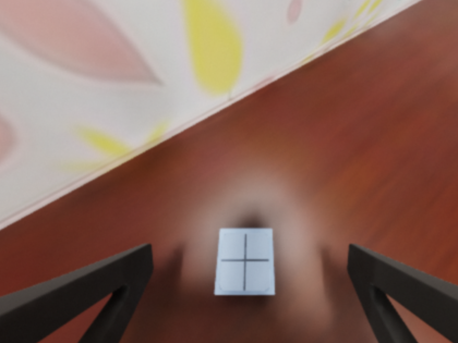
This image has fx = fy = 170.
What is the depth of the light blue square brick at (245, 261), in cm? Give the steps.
Physical size ≈ 3.2 cm
Opposite edges: (217, 261), (273, 261)
Apparent size = 273 − 217 = 56 px
Depth = focal length × physical size / apparent size = 170 × 3.2 / 56 = 9.7 cm
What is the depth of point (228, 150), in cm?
14.9
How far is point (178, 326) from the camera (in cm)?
9.7
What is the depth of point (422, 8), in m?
0.269
